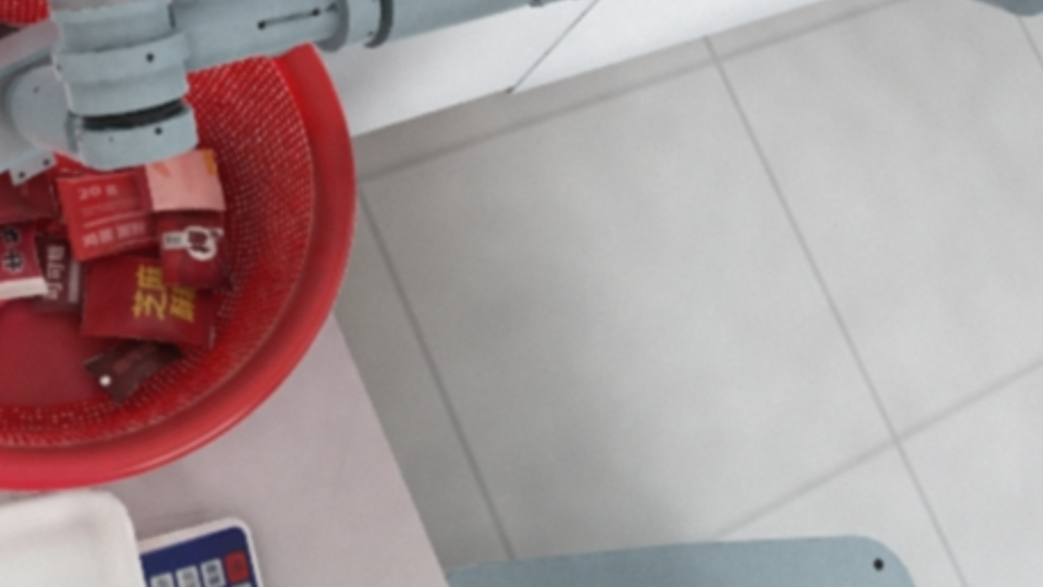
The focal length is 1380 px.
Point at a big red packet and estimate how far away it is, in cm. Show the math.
Pixel: (156, 311)
Opposite edges: (84, 293), (213, 307)
Size in the image = sqrt((213 - 84)^2 + (307 - 293)^2) = 130 px
Physical size ≈ 8.0 cm
Depth = focal length * physical size / size in the image = 1380 * 8.0 / 130 = 84.9 cm
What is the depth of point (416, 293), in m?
1.749
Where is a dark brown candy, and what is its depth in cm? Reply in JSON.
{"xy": [122, 364], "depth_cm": 84.5}
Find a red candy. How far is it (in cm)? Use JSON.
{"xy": [7, 247], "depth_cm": 84.1}
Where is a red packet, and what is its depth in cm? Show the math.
Pixel: (108, 213)
Opposite edges: (64, 221), (141, 203)
Size in the image = sqrt((141 - 64)^2 + (221 - 203)^2) = 79 px
Physical size ≈ 4.8 cm
Depth = focal length * physical size / size in the image = 1380 * 4.8 / 79 = 83.8 cm
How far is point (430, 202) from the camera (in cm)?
179.6
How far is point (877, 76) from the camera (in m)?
2.141
